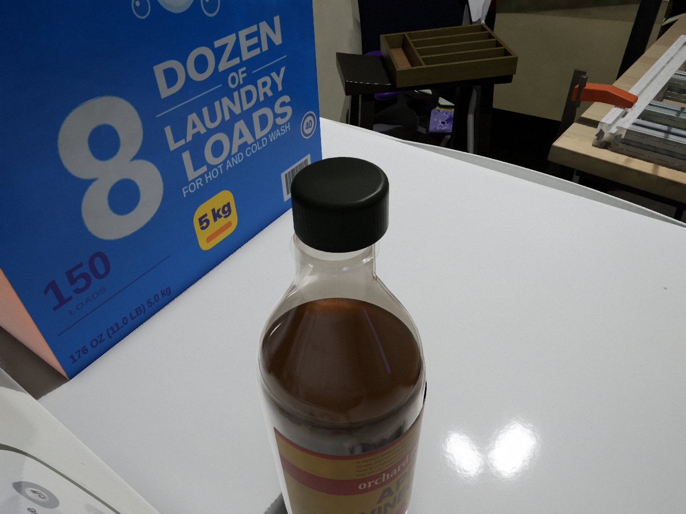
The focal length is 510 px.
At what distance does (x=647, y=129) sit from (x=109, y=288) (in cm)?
69.5

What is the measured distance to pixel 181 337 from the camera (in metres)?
0.36

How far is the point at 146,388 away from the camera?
325 millimetres

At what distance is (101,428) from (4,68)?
0.658 feet

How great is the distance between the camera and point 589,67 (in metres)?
1.55

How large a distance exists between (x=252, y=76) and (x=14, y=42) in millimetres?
165

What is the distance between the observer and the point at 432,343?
1.140 feet

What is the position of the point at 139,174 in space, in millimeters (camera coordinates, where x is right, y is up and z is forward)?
(-127, 51, 322)

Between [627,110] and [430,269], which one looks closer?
[430,269]

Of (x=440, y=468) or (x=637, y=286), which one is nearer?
(x=440, y=468)

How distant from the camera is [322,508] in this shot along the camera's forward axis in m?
0.20

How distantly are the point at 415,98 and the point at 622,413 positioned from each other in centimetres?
176.8

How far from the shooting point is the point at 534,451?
0.29 m

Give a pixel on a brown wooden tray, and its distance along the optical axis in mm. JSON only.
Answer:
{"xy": [417, 50], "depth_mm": 1379}

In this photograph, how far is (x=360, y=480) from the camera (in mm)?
188

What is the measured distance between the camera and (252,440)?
0.30 metres

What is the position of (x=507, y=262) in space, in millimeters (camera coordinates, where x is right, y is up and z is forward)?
(131, -4, 409)
